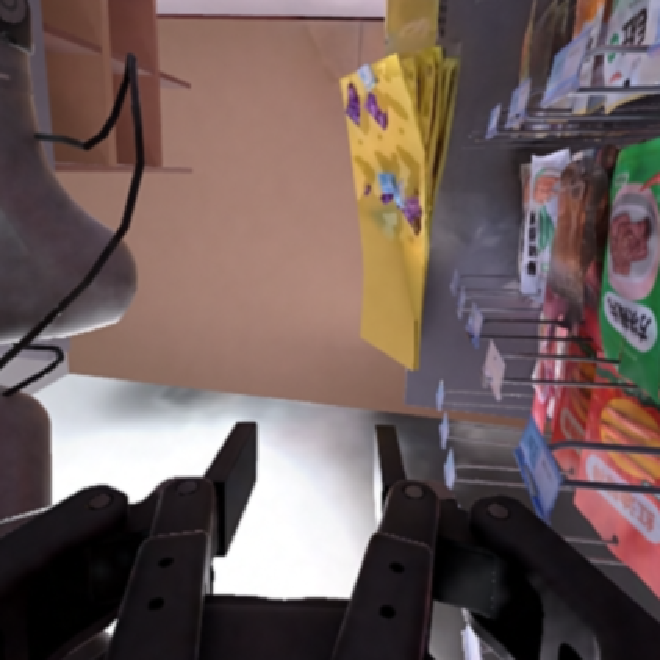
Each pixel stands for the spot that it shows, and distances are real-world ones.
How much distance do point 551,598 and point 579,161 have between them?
668 millimetres

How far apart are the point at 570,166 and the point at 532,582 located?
699mm

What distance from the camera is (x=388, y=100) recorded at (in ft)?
3.066

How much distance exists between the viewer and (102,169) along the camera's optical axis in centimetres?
156.4

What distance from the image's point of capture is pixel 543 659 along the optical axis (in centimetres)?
8.9

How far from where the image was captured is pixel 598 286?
0.577 m

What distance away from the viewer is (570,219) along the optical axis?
617mm

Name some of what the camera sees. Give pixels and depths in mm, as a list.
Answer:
- yellow packaging (385, 257): 1146 mm
- green snack packets (632, 271): 443 mm

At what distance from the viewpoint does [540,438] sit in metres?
0.365

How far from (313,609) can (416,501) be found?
0.034m

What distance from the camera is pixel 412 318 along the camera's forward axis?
1.095 metres

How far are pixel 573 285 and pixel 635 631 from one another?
62.0cm

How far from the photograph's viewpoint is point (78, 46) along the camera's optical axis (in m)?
1.364

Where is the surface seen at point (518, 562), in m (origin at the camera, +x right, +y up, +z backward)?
(0.038, -0.045, -0.094)

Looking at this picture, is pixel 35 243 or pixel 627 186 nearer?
pixel 35 243

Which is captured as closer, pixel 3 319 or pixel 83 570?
pixel 83 570

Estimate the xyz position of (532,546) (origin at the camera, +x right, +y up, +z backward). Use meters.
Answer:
(0.041, -0.042, -0.094)

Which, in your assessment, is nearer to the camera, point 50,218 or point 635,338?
point 50,218
